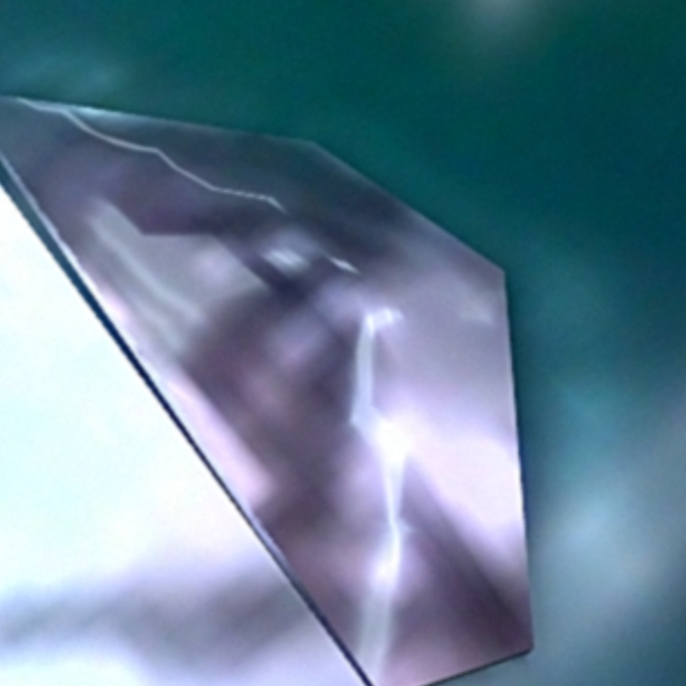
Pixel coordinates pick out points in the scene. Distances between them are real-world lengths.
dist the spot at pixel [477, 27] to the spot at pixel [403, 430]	12.3 cm.
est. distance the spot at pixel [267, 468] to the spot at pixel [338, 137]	9.1 cm.
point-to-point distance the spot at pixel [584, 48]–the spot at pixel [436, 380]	11.2 cm.
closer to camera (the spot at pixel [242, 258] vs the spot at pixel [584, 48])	The spot at pixel [242, 258].
